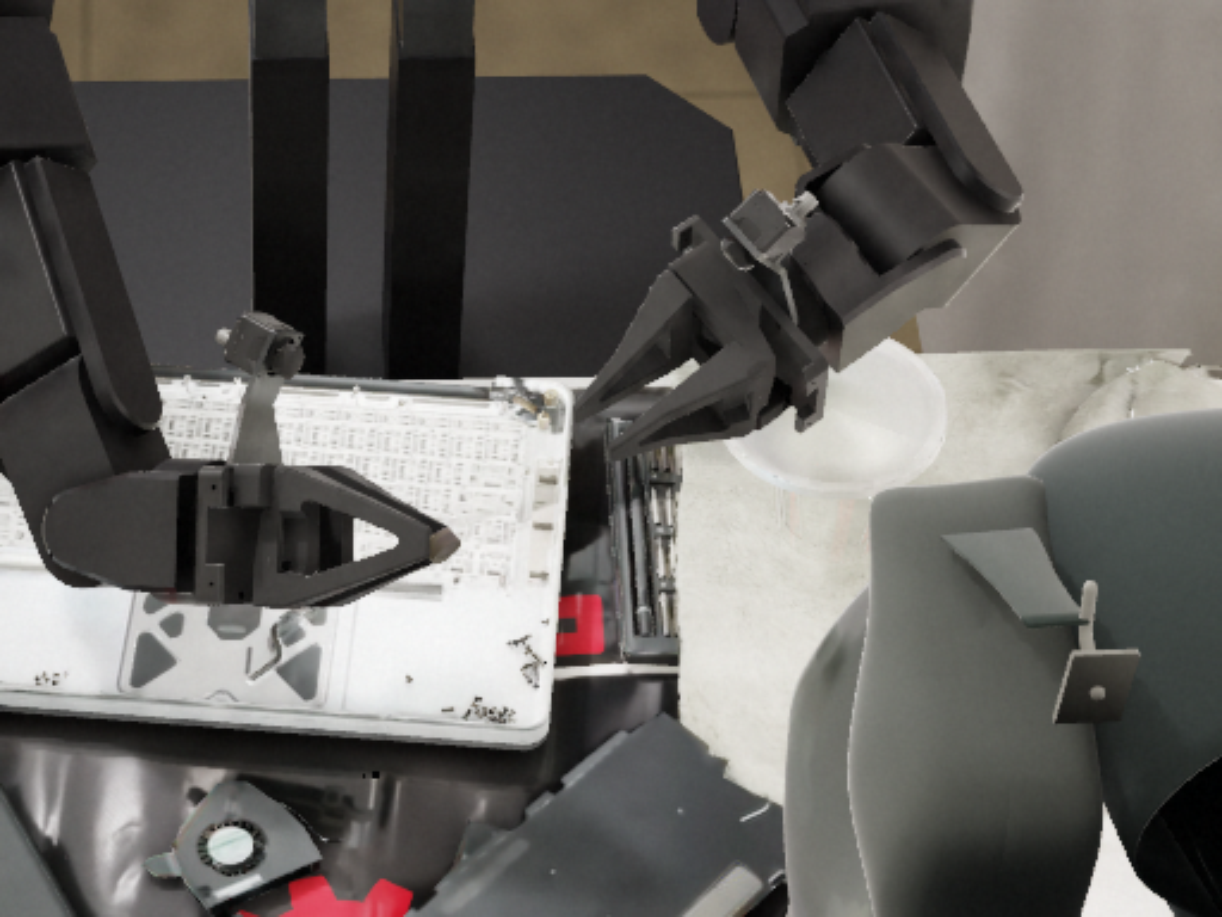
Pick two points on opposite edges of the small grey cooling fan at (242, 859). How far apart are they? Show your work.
Physical size ~ 5.6 cm
Edge pixels: (191, 813), (274, 889)
Size in pixels = sqrt((274 - 191)**2 + (889 - 813)**2) = 113 px
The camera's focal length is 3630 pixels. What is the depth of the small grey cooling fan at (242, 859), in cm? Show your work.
Distance = focal length * physical size / size in pixels = 3630 * 5.6 / 113 = 179.9 cm
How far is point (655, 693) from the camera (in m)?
1.843
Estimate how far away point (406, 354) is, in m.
2.550
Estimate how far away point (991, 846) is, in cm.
127.7
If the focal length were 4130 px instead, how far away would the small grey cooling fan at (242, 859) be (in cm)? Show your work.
Distance = focal length * physical size / size in pixels = 4130 * 5.6 / 113 = 204.7 cm
